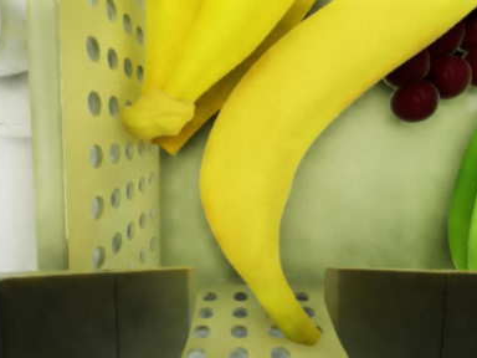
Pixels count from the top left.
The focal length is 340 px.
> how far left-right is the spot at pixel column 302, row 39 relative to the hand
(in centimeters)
1.7 cm to the right
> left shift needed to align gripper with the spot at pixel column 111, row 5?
Yes
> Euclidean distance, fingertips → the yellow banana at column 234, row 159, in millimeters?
44 mm
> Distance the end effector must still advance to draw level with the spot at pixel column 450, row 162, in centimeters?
6.6 cm
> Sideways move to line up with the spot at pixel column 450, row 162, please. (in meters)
0.094 m to the right
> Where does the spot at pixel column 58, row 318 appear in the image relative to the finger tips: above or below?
Below
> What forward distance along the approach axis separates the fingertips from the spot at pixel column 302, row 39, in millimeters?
31 mm
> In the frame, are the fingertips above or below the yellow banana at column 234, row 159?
Below
